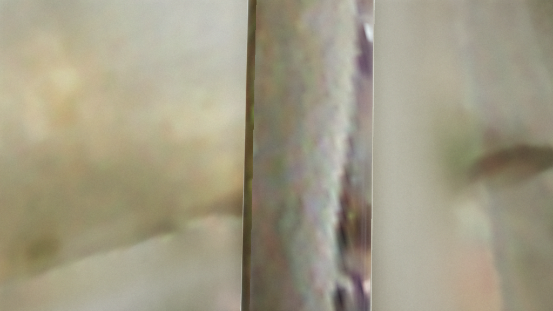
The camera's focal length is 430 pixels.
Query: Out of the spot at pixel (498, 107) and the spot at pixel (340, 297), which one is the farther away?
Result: The spot at pixel (498, 107).
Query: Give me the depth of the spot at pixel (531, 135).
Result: 5.4 inches.
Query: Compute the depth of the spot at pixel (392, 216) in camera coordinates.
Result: 5.3 inches.
